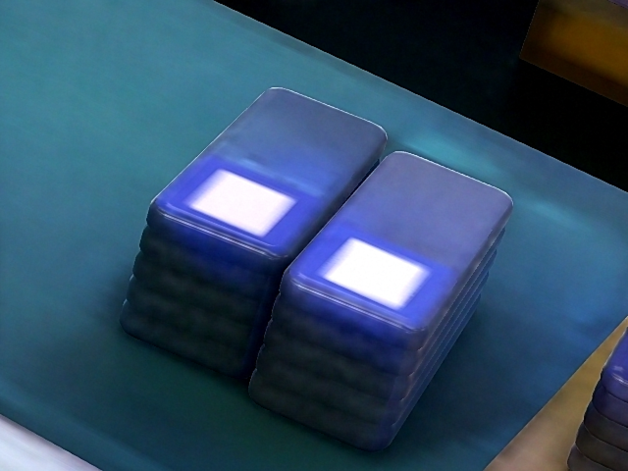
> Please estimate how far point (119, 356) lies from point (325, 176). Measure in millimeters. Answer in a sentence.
From point (119, 356) to point (325, 176) it is 109 mm.
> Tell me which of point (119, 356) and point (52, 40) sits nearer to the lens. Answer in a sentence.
When point (119, 356) and point (52, 40) are compared by distance to the camera, the closer is point (119, 356).
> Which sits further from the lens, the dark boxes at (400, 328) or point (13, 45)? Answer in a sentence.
For point (13, 45) versus the dark boxes at (400, 328), the deeper object is point (13, 45).
